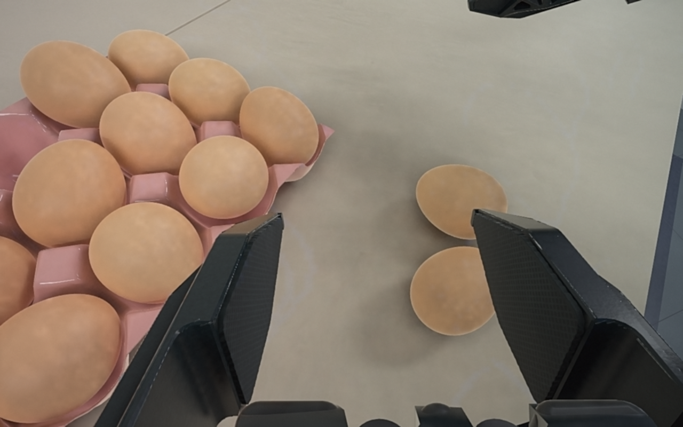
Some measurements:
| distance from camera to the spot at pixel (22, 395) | 11.6 cm |
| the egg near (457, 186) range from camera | 19.9 cm |
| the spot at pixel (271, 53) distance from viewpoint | 30.1 cm |
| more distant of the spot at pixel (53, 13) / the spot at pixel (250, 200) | the spot at pixel (53, 13) |
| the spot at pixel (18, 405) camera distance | 11.6 cm |
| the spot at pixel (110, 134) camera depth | 16.9 cm |
